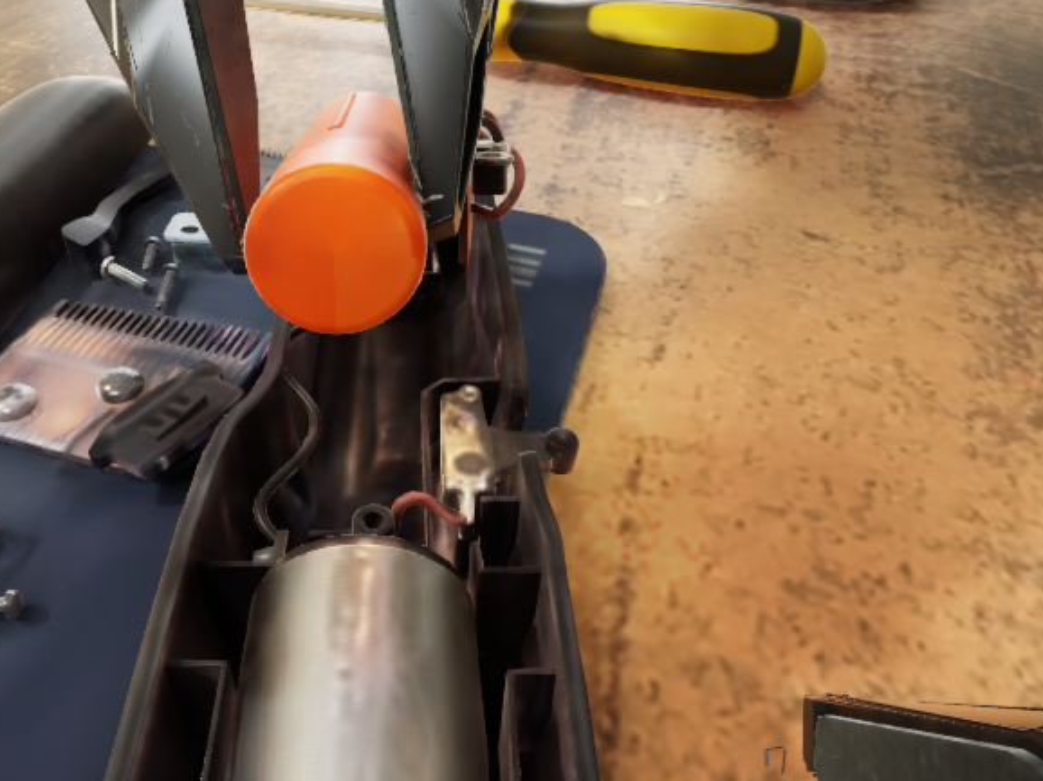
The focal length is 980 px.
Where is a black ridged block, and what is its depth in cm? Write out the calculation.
Location: (147, 430)
Edge pixels: (110, 465), (223, 380)
Size in pixels = √((223 − 110)² + (465 − 380)²) = 141 px
Physical size ≈ 2.4 cm
Distance = focal length × physical size / size in pixels = 980 × 2.4 / 141 = 16.7 cm
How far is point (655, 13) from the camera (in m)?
0.270
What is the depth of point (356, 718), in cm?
9.6
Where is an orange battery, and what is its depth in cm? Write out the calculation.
Location: (302, 258)
Edge pixels: (244, 235), (418, 198)
Size in pixels = √((418 − 244)² + (235 − 198)²) = 178 px
Physical size ≈ 1.8 cm
Distance = focal length × physical size / size in pixels = 980 × 1.8 / 178 = 9.9 cm
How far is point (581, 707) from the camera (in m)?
0.100
